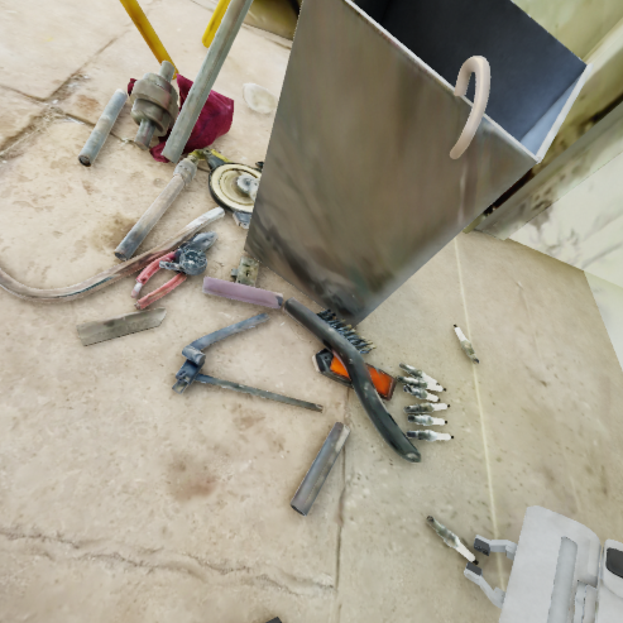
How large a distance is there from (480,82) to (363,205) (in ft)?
0.514

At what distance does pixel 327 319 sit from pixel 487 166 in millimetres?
301

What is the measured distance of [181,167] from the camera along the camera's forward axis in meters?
0.547

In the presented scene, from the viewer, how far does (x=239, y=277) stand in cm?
50.4

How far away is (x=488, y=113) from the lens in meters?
0.434

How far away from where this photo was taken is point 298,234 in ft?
1.500

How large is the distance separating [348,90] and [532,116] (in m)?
0.251

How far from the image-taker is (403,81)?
277 millimetres

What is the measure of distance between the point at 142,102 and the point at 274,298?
41.5 centimetres

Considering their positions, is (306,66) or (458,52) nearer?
(306,66)

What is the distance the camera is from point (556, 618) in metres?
0.351

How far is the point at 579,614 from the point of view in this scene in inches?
13.42

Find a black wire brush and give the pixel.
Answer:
[327, 336]

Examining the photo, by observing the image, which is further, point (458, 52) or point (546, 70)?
point (458, 52)

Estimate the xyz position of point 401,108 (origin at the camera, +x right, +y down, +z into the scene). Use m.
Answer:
(0.069, -0.169, 0.290)

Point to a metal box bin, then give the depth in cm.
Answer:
[406,95], 28.2 cm

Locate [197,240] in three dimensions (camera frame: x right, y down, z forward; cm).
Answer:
(-19.9, -11.3, 50.9)

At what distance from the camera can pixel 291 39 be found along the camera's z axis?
1.018 m

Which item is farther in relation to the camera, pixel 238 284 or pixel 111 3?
pixel 111 3
